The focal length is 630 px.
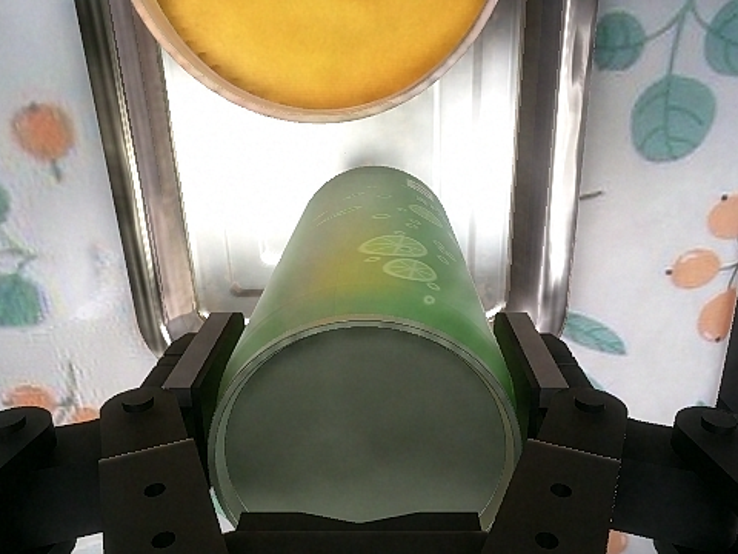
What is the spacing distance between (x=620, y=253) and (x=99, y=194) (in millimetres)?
226

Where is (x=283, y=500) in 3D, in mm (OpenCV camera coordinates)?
(-16, 41, 116)

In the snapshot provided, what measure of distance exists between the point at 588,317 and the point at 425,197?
0.13 m

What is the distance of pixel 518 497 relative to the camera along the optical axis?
0.07 metres

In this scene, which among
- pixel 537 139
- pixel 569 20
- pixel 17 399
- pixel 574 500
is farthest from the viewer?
pixel 17 399

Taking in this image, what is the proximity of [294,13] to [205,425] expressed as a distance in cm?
13.6

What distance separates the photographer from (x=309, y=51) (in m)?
0.20

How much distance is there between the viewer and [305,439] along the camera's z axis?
112 mm

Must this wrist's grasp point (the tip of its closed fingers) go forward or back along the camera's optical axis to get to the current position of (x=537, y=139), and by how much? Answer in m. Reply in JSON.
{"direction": "forward", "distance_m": 0.097}

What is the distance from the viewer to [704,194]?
10.25 inches

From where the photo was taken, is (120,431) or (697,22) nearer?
(120,431)

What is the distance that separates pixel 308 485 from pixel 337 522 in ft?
0.12

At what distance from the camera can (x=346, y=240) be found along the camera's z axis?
139 mm

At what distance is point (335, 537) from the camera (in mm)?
76

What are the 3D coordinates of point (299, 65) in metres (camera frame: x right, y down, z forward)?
(-0.022, -0.067, 0.200)

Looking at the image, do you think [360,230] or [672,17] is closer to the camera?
[360,230]

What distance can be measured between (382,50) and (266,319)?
115 millimetres

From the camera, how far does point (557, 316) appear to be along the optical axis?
264mm

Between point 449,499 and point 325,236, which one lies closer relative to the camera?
point 449,499

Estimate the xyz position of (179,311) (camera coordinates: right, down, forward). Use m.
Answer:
(-0.083, 0.015, 0.276)

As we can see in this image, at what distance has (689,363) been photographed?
0.29 meters

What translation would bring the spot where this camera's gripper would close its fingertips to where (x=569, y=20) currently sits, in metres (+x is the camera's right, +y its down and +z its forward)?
(0.071, -0.108, 0.073)

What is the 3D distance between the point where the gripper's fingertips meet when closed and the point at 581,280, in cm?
16.4

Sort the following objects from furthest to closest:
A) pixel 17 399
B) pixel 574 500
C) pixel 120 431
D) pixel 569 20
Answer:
pixel 17 399, pixel 569 20, pixel 120 431, pixel 574 500

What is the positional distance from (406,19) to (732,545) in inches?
6.31

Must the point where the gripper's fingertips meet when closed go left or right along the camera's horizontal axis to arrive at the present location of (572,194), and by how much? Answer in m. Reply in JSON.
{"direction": "right", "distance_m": 0.080}

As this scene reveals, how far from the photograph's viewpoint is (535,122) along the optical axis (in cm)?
24.2
